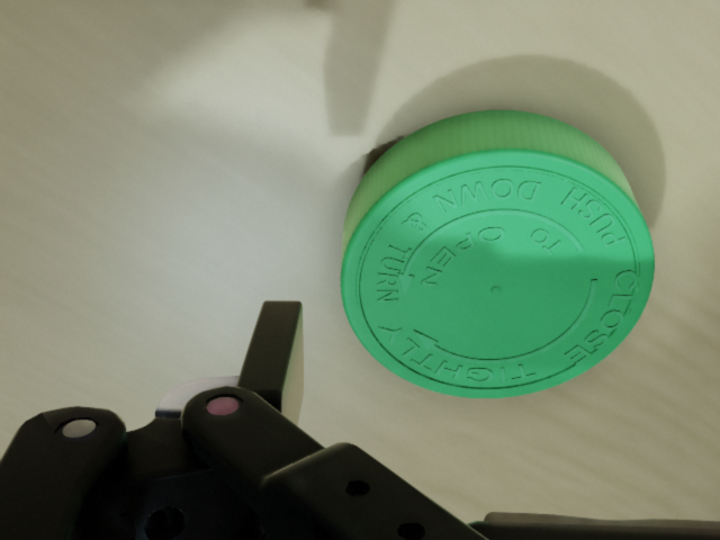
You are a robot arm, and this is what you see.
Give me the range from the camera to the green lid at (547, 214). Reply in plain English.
The depth is 16.8 centimetres.
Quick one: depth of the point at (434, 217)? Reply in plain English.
About 16.9 centimetres.
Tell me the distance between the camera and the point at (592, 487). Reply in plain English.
Looks like 24.7 centimetres.
